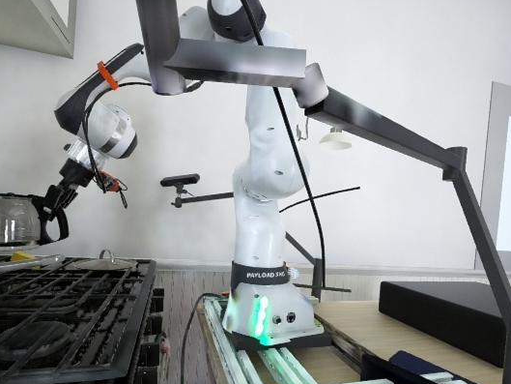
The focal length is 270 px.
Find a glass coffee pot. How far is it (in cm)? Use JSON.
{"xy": [21, 224], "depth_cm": 65.7}
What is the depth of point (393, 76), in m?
1.394
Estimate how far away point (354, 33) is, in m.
1.329
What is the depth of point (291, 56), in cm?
22.1
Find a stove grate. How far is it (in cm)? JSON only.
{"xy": [122, 361], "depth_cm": 35.7}
